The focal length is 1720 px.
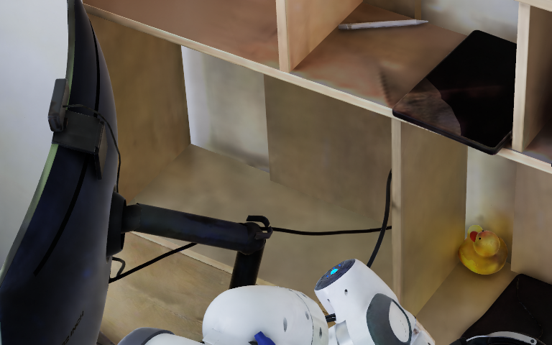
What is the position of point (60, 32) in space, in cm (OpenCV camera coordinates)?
(-41.9, -27.2, 335.2)

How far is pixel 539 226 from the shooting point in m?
2.88

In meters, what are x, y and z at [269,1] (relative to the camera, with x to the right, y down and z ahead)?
(-0.011, -0.280, 2.813)

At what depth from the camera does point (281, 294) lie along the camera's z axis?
2.02 metres

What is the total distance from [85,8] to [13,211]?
107.2cm

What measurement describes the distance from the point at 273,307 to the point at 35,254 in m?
0.47

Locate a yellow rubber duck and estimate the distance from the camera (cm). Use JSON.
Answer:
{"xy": [486, 256], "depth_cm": 294.2}

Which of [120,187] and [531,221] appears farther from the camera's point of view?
[120,187]

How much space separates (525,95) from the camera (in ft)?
7.94

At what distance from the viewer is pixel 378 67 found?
265.9 centimetres

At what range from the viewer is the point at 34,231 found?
2338 millimetres

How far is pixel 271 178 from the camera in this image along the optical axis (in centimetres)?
319.0

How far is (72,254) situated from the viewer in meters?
2.41

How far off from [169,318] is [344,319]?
29.16 inches

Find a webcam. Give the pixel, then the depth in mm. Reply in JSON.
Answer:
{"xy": [87, 136], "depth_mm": 2493}

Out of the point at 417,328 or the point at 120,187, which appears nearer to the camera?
the point at 417,328

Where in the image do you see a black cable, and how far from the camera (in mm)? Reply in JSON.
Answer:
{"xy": [284, 231], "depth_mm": 2737}

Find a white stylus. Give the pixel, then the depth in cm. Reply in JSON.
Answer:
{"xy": [371, 24], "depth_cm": 273.6}

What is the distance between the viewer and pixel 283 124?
10.124 ft

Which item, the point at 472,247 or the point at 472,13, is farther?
the point at 472,247

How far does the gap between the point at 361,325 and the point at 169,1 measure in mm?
807
